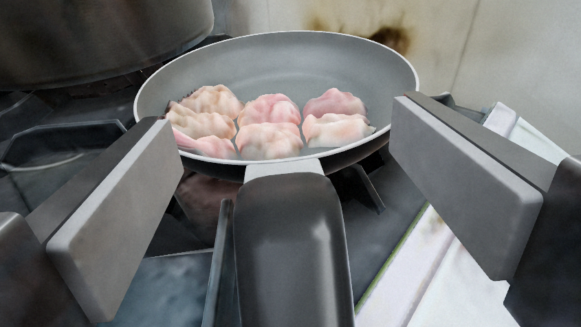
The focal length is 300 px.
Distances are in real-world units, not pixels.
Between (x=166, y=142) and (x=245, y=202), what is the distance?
0.030 metres

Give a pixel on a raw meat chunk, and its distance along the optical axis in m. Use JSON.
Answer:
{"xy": [330, 124], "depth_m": 0.189}

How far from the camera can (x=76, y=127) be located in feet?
0.790

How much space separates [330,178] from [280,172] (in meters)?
0.085

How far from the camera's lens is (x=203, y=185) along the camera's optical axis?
224 millimetres

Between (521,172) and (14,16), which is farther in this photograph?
(14,16)

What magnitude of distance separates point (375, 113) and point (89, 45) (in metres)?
0.266

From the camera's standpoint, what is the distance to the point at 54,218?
4.4 centimetres

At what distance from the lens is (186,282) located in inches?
6.25

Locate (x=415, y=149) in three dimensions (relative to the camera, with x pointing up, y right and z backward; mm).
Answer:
(4, 30, -73)

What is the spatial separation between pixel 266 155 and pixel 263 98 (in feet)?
0.193

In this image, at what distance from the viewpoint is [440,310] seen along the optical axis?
0.480 ft

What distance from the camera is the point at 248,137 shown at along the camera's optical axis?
0.624 feet

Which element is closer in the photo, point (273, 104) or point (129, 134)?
point (129, 134)

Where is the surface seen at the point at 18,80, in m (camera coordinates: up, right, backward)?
(0.079, -0.257, -0.275)

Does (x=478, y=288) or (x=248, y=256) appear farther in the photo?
(x=478, y=288)

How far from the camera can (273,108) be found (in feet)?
0.695

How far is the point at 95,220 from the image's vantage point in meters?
0.046
